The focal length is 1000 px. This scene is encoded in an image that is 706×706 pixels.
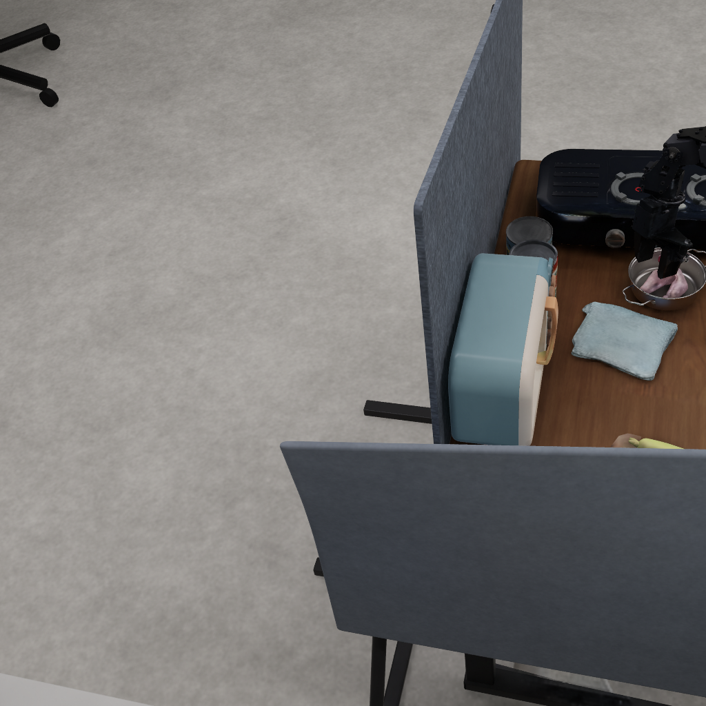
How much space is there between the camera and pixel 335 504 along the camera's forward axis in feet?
3.695

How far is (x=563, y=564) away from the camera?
1125mm

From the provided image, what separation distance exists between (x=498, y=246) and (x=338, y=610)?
0.570 m

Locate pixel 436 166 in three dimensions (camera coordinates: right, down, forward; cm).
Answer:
(8.2, -18.5, 98.8)

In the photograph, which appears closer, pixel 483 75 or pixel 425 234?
pixel 425 234

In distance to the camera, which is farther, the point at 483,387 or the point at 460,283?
the point at 460,283

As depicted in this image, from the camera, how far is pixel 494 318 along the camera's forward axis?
116.4 centimetres

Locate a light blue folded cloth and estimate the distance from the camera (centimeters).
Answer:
[636,350], 129.0 centimeters

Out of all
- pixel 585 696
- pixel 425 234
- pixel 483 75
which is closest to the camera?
pixel 425 234

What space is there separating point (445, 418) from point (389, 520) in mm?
155

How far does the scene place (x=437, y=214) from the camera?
1016 millimetres

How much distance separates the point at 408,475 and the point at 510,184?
0.679 metres

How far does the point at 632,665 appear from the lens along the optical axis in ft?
4.077

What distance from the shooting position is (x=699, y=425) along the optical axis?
1209mm

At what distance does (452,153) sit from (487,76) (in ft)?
0.771

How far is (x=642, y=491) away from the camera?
1.015m

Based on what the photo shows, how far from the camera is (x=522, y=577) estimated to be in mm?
1163

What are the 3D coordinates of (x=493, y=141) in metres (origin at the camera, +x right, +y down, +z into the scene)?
(0.193, -0.289, 1.366)
